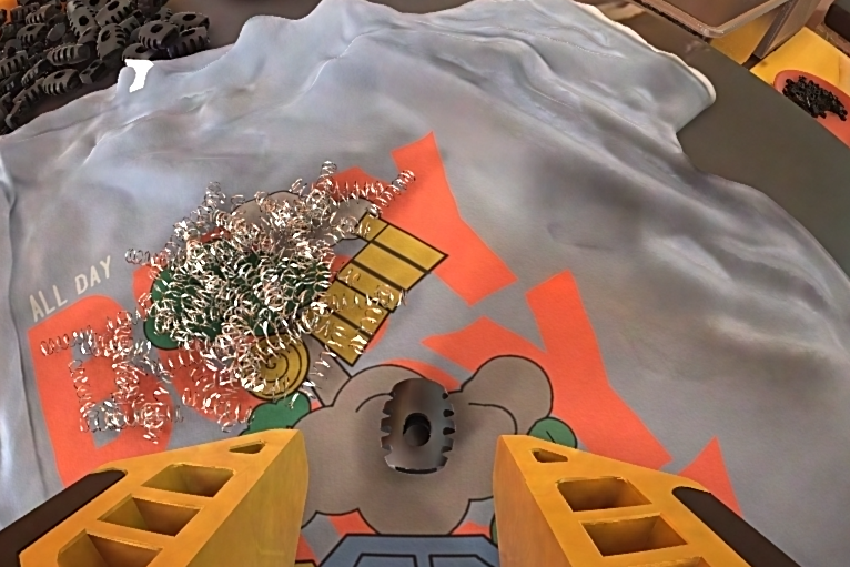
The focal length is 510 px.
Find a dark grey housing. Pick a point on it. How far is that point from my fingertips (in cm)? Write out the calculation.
Where the fingertips would meet: pixel (397, 455), depth ≈ 9.2 cm
Dark grey housing: pixel (405, 407), depth ≈ 10.9 cm
Ahead = object depth − fingertip depth = 10.9 − 9.2 = 1.7 cm
Right of the fingertips ≈ 0.1 cm
Down from the fingertips ≈ -0.5 cm
Distance = √(ahead² + right² + down²) = √(1.7² + 0.1² + (-0.5)²) = 1.8 cm
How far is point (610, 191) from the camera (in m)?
0.148
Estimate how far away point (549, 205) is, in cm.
14.9
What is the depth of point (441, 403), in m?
0.110
